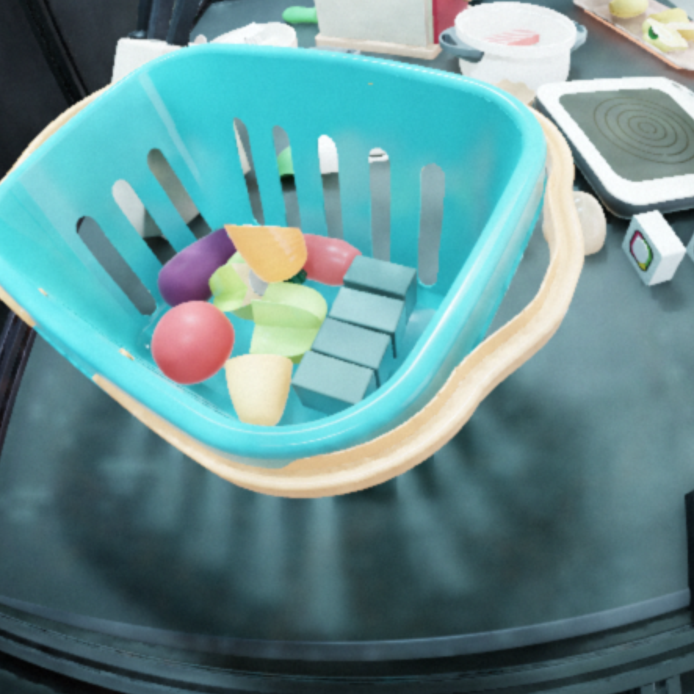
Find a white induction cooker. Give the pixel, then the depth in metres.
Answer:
(666,124), 0.299 metres

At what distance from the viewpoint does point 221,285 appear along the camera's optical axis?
0.920 feet

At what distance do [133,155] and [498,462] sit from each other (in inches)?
10.44

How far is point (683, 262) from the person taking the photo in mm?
274

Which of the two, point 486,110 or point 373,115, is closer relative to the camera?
point 486,110

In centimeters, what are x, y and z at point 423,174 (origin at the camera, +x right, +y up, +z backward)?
(5.7, 12.8, -34.9)

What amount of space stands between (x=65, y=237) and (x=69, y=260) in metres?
0.014

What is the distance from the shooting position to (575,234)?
0.466ft

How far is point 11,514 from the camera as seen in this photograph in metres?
0.256

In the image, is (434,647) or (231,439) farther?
(434,647)

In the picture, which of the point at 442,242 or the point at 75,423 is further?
the point at 75,423

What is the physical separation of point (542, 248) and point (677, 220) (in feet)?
0.377

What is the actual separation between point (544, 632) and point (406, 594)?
66mm

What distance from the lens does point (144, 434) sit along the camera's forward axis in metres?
0.273

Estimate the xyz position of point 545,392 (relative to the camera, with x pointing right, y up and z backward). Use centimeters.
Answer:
(10.6, -2.6, -24.9)

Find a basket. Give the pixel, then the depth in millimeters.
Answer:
[389, 96], 205 millimeters

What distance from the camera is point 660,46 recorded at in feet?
1.292

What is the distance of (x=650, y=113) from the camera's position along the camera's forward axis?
12.11 inches

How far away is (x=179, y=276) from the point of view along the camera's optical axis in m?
0.281
